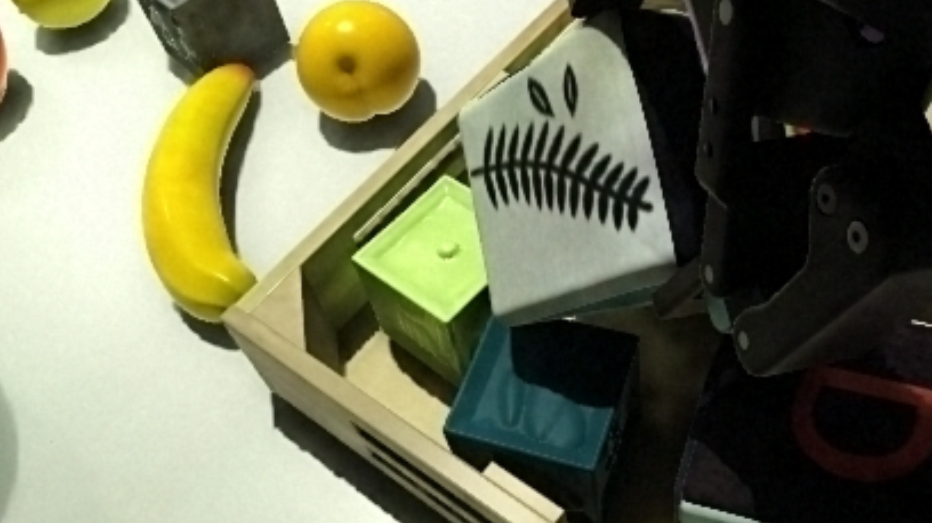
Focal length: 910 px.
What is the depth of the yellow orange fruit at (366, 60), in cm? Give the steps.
Physical span ≈ 6.0 cm
Edges: (295, 60), (419, 60)
Span in pixels = 419 − 295 = 124 px
Distance from the camera = focal length × physical span / span in pixels = 910 × 6.0 / 124 = 44.0 cm
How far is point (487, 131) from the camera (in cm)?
29.0
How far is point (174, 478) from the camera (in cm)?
37.5
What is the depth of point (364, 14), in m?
0.433
